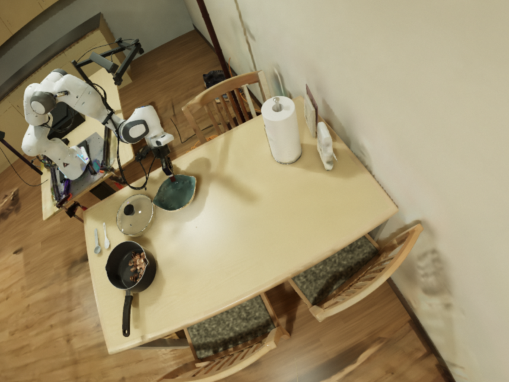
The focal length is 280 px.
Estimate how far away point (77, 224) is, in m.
2.27
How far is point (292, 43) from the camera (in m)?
1.18
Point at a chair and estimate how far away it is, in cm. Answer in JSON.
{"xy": [239, 328], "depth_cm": 117.6}
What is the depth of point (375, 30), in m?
0.65
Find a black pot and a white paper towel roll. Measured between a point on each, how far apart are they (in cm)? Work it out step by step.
Black pot: pixel (115, 271), depth ≈ 106.8 cm
White paper towel roll: pixel (277, 134), depth ≈ 103.5 cm
Gap in the image plane ≈ 88.3 cm
Depth gap = 106.8 − 103.5 = 3.3 cm
Straight-line distance = √(gap in the image plane² + depth gap²) = √(88.3² + 3.3²) = 88.4 cm
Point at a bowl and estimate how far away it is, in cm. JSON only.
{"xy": [185, 191], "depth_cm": 119.9}
